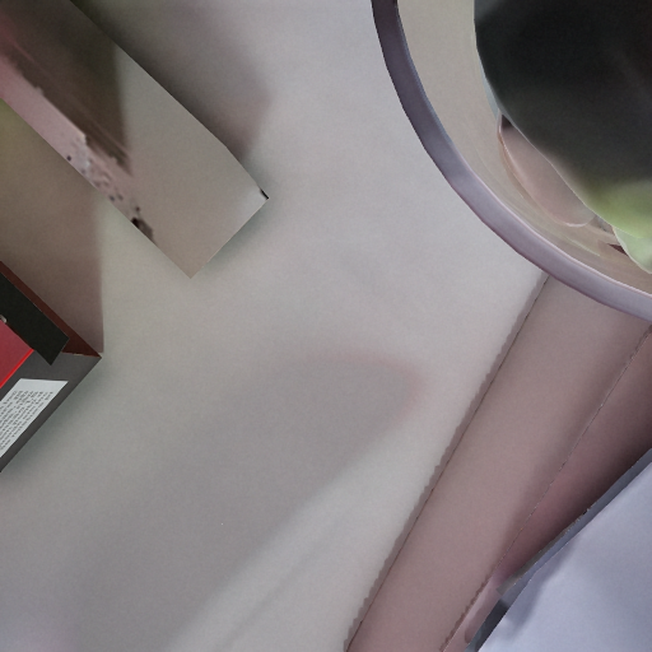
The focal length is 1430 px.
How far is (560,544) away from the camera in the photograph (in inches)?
15.34

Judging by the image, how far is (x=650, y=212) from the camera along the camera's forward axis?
310 mm

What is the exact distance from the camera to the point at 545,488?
39.5 centimetres

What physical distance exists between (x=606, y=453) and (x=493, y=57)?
127 millimetres

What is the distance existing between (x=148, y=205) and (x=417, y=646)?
5.75 inches

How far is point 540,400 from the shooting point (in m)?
0.397

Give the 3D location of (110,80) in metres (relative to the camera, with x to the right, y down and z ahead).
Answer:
(-0.062, -0.070, 0.408)

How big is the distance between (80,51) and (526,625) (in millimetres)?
203

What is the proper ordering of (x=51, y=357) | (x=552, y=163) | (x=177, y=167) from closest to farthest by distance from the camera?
(x=552, y=163)
(x=51, y=357)
(x=177, y=167)

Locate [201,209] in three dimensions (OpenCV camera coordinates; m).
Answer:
(-0.035, -0.033, 0.406)

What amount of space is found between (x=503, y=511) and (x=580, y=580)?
29mm

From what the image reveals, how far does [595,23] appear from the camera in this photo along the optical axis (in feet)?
1.005

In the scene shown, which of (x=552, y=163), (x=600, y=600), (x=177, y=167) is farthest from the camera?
(x=177, y=167)

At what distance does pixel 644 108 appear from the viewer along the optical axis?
1.010 ft

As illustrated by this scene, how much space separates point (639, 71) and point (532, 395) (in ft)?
0.386

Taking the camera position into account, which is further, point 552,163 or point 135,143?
point 135,143

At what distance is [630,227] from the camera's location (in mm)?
313

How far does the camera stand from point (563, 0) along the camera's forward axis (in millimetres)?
308

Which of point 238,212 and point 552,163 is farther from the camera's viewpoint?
point 238,212

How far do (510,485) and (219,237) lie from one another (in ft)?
0.352

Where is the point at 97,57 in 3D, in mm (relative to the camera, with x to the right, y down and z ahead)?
(-65, -76, 408)

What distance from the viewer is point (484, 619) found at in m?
0.394

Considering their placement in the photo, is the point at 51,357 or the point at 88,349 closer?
the point at 51,357
